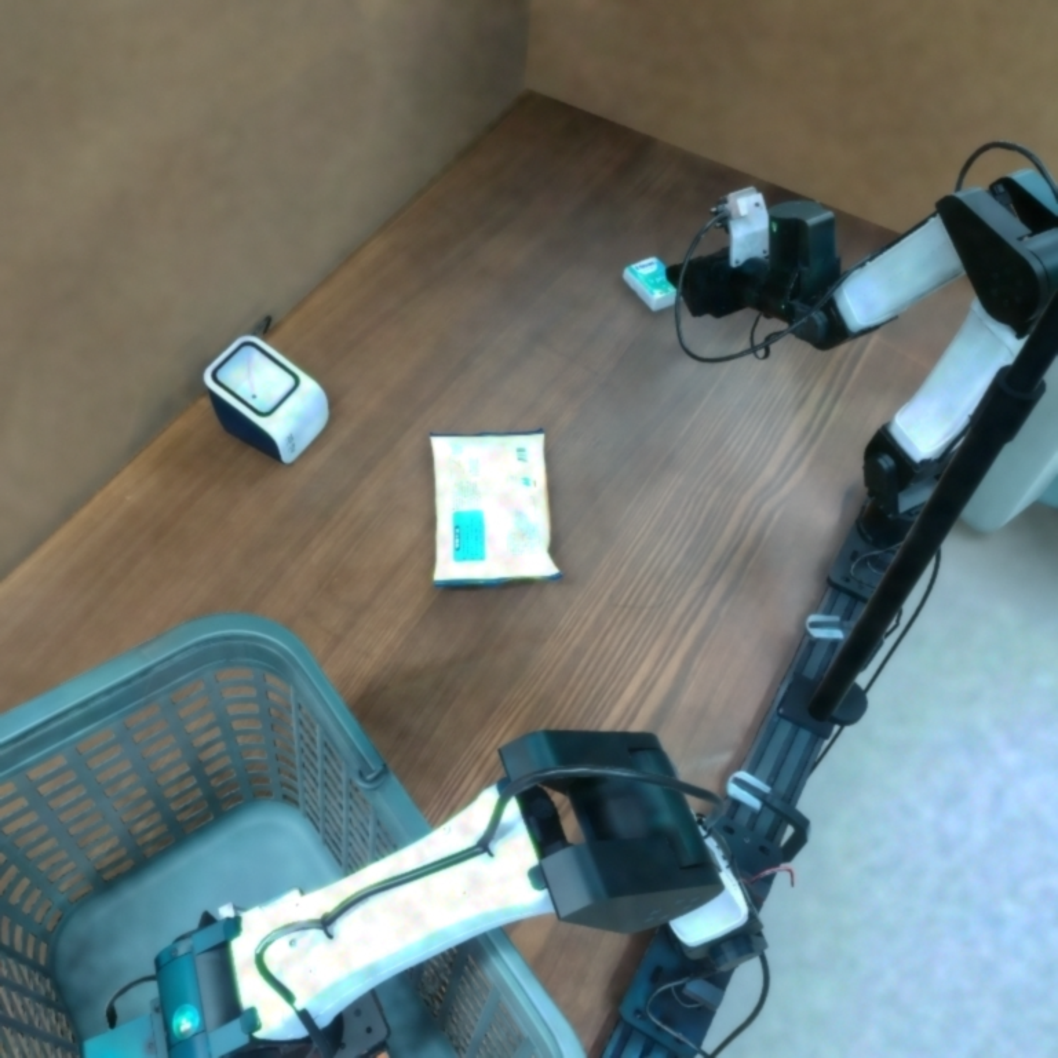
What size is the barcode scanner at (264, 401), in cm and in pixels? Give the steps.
True size ≈ 13.7 cm
Edges: (213, 362), (312, 439)
Size in pixels = √((312 − 213)² + (439 − 362)²) = 125 px
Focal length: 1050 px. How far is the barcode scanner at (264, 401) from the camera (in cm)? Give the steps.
Depth = focal length × true size ÷ size in pixels = 1050 × 13.7 ÷ 125 = 115.1 cm
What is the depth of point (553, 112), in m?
1.64
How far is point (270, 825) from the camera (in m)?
0.93
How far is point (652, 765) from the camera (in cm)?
57.8
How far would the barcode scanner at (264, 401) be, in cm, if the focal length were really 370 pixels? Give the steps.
Depth = focal length × true size ÷ size in pixels = 370 × 13.7 ÷ 125 = 40.6 cm
